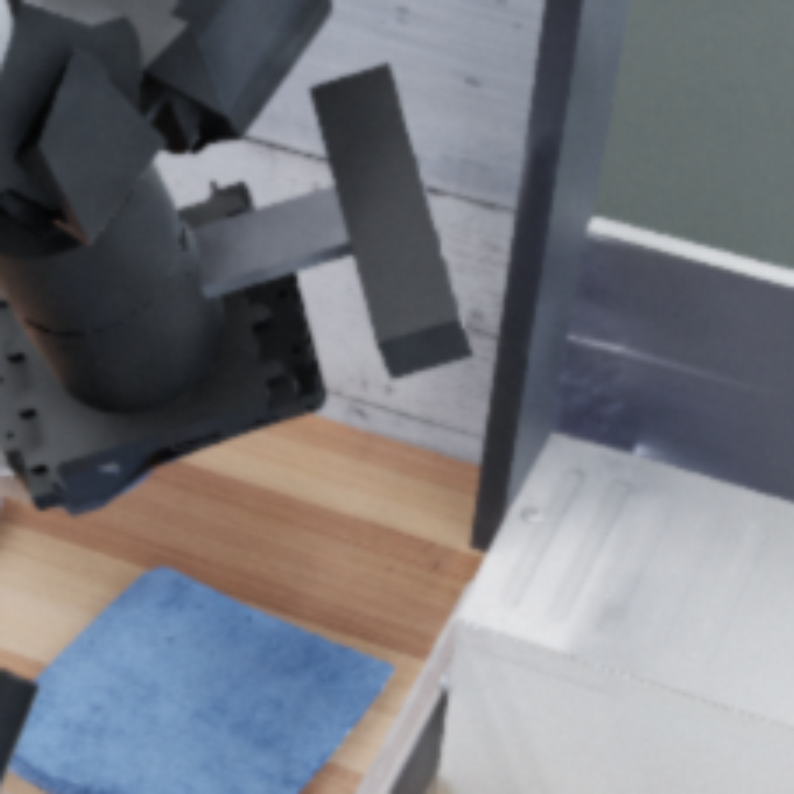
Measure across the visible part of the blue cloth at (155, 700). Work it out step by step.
True size ≈ 10.3 cm
Edge pixels: (56, 657), (317, 771)
Size in pixels = √((317 - 56)² + (771 - 657)²) = 285 px
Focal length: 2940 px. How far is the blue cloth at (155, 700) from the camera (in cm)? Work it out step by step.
Distance = focal length × true size / size in pixels = 2940 × 10.3 / 285 = 106.3 cm
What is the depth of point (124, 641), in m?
1.039
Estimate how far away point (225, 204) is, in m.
0.913
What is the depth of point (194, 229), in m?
0.877
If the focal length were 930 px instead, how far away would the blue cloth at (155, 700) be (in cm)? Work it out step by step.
Distance = focal length × true size / size in pixels = 930 × 10.3 / 285 = 33.6 cm
